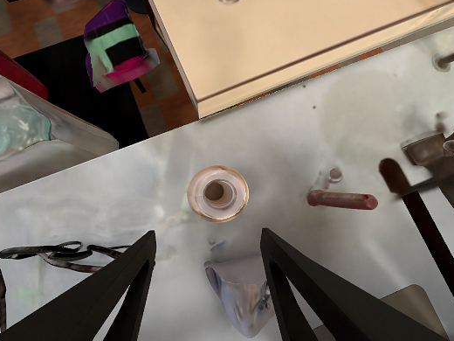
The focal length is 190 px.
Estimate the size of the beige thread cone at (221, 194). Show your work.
Real size ≈ 3.7 cm
Endpoints: (187, 194), (248, 194)
Size in the image = 248 - 187 = 61 px
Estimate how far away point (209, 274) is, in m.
0.192
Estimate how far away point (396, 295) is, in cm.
20.1
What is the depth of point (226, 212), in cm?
10.2
